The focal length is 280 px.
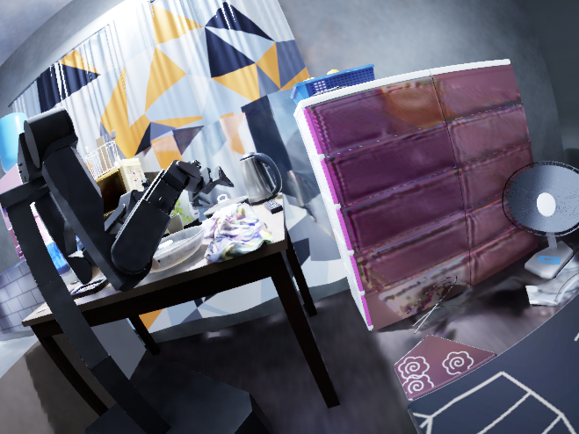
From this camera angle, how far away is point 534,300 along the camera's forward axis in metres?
0.89

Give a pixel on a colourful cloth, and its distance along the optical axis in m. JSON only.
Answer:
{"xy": [245, 232], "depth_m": 0.763}

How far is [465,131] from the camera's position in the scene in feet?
3.43

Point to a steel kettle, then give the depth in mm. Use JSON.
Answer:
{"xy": [264, 186], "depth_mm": 1260}

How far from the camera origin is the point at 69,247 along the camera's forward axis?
73.1 cm

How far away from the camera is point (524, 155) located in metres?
1.08

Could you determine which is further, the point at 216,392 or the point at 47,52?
the point at 47,52

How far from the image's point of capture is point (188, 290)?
0.74 m

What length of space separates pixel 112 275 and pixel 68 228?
0.51m

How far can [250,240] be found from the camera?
2.390 ft

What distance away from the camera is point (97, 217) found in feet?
1.49

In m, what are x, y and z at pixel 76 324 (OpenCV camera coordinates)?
(-0.570, 0.287, 0.550)

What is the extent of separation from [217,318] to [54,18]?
2.54 m

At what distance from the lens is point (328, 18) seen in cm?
130.7

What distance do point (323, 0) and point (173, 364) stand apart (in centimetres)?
208.0

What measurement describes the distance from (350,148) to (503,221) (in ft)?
3.04

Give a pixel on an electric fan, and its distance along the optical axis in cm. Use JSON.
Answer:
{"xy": [555, 203], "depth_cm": 90.1}

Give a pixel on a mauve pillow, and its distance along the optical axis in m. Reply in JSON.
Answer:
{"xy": [435, 365], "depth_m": 0.848}

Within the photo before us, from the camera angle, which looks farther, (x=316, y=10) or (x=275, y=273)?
(x=316, y=10)

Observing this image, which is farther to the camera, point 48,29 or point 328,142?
point 48,29

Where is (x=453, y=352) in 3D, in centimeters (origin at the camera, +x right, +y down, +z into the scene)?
(64.8, 52.6, 86.3)

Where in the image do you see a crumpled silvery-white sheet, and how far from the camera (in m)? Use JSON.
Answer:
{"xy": [545, 291], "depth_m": 0.896}
